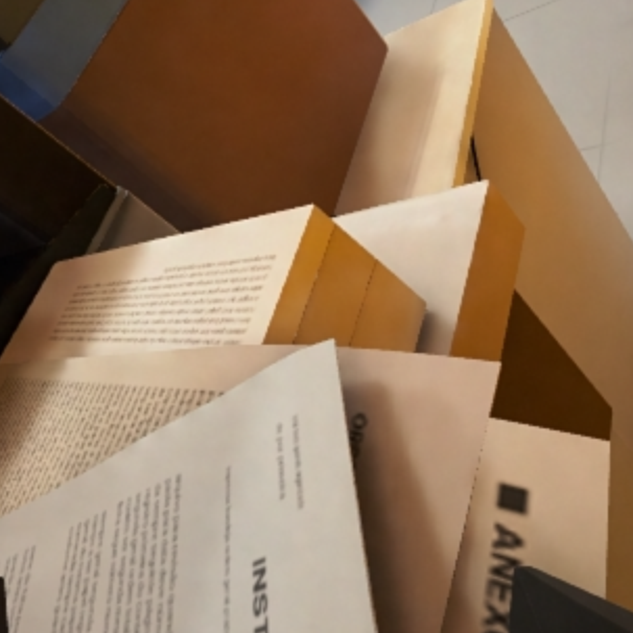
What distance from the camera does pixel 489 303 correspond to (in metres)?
0.294

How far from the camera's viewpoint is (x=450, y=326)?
272mm

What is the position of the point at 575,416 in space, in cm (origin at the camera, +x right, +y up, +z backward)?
(14.6, -5.5, -38.7)

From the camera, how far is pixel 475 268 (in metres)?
0.285

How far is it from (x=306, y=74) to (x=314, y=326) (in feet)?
1.795

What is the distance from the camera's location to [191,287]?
25.7 centimetres

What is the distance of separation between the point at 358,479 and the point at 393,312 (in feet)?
0.354

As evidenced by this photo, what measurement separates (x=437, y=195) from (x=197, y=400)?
173 millimetres

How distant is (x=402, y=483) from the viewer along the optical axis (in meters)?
0.164

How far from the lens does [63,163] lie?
39.8 cm

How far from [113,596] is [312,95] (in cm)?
62.7

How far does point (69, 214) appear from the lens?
40.1 cm

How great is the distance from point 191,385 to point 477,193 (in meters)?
0.169

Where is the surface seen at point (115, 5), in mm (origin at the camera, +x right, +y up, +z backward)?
(-171, 268, -489)

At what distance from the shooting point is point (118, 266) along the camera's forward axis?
0.312 m

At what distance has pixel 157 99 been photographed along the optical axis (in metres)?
0.533

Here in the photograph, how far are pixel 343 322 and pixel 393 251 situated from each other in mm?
87

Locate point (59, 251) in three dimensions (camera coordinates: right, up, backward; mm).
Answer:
(-172, 44, -392)
